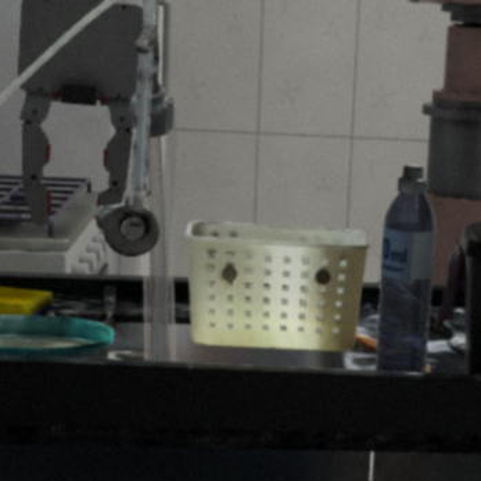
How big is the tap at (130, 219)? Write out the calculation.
Actual span ≈ 6.1 cm
Edge pixels: (130, 190), (130, 256)
Span in the image = 256 - 190 = 66 px
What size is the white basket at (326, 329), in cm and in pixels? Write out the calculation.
Actual span ≈ 16.0 cm
Edge pixels: (188, 282), (361, 292)
Span in the image = √((361 - 188)² + (292 - 282)²) = 173 px
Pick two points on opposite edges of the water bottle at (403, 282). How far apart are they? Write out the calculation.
Actual span ≈ 5.2 cm
Edge pixels: (381, 281), (432, 284)
Span in the image = √((432 - 381)² + (284 - 281)²) = 51 px
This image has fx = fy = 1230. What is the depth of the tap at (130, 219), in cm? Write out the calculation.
Depth = focal length · actual span / span in the image = 1230 · 6.1 / 66 = 113.7 cm
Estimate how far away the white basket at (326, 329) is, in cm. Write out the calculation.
Depth = focal length · actual span / span in the image = 1230 · 16.0 / 173 = 113.8 cm
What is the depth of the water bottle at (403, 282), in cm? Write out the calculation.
Depth = focal length · actual span / span in the image = 1230 · 5.2 / 51 = 125.4 cm
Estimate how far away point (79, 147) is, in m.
2.654
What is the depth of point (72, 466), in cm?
129.1
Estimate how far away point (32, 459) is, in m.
1.285
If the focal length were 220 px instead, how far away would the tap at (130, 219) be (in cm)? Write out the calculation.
Depth = focal length · actual span / span in the image = 220 · 6.1 / 66 = 20.3 cm
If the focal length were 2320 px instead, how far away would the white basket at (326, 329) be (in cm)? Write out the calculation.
Depth = focal length · actual span / span in the image = 2320 · 16.0 / 173 = 214.6 cm
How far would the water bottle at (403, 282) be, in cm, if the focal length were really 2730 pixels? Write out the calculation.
Depth = focal length · actual span / span in the image = 2730 · 5.2 / 51 = 278.4 cm
